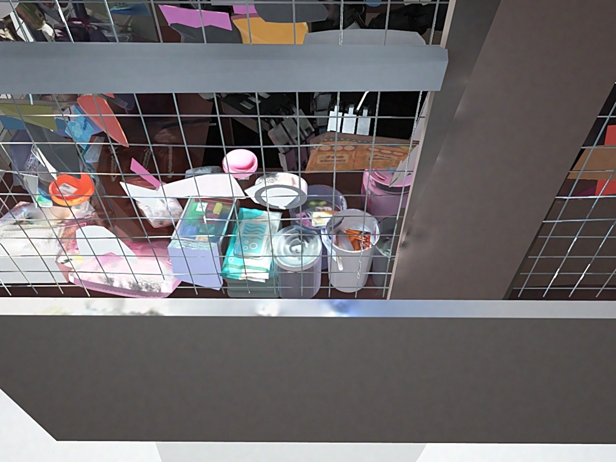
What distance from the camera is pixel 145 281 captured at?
1103mm

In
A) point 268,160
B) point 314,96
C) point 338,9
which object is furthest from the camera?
point 268,160

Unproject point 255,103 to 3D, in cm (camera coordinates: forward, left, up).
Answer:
(118.8, 11.3, 27.6)

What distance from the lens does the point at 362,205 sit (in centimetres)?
121.5

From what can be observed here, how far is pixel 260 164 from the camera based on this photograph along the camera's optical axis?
75.25 inches

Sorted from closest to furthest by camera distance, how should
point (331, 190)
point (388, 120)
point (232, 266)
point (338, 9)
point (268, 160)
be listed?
point (232, 266) → point (331, 190) → point (338, 9) → point (268, 160) → point (388, 120)

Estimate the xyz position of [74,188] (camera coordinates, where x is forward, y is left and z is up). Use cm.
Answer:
(118.5, 50.5, 9.1)

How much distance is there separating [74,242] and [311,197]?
0.518 m

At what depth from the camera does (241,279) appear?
43.28 inches

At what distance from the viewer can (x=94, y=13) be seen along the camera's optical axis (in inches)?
65.18

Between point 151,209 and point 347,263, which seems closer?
point 347,263

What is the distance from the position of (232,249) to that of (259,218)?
0.097m

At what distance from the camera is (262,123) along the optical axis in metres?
1.152

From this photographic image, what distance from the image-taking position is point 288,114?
1.175m

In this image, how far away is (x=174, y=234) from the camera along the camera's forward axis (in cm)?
112.8

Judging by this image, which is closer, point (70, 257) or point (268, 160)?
point (70, 257)

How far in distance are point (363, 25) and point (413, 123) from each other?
74.9cm

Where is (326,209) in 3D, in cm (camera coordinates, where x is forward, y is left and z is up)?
(117.7, -3.9, 4.6)

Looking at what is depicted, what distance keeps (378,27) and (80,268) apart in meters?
0.862

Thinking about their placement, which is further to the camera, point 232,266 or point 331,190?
point 331,190

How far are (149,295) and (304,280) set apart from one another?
31.4cm

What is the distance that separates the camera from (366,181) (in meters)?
1.158

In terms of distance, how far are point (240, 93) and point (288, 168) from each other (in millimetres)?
198
